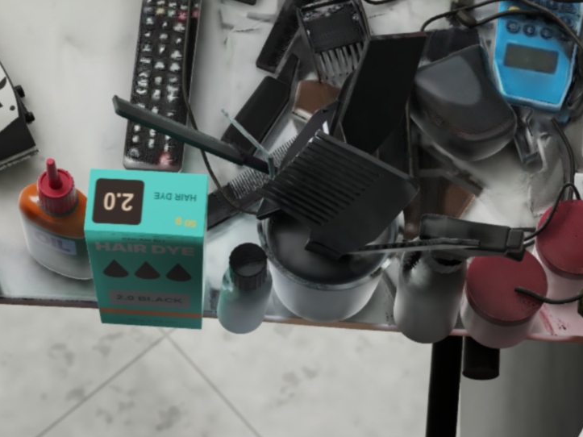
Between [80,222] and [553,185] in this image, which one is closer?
[80,222]

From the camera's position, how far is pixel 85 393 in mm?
2531

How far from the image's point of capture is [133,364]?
254.8 cm

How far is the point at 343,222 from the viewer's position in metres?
1.34

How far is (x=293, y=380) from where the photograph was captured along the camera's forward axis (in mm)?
2546

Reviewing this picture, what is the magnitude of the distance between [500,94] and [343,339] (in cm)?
105.5

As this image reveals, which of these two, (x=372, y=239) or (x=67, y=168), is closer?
(x=372, y=239)

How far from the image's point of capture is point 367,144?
142.7cm

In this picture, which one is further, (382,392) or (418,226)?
(382,392)

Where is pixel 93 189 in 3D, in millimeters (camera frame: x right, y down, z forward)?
(-125, -19, 1340)

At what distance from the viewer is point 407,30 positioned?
5.262ft

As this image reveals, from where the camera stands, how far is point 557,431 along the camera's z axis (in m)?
1.73

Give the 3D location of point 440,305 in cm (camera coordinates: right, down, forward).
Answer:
(10.1, 5.9, 143.2)

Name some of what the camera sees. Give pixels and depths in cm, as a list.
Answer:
- black guard comb (331, 29): 158.8 cm
- small bottle (240, 287): 142.7 cm
- teal product box (153, 289): 142.4 cm

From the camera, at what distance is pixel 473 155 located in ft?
5.05

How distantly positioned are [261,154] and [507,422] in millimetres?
617

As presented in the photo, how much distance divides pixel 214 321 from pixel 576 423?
3.271 ft

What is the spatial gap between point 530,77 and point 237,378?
1.04 meters
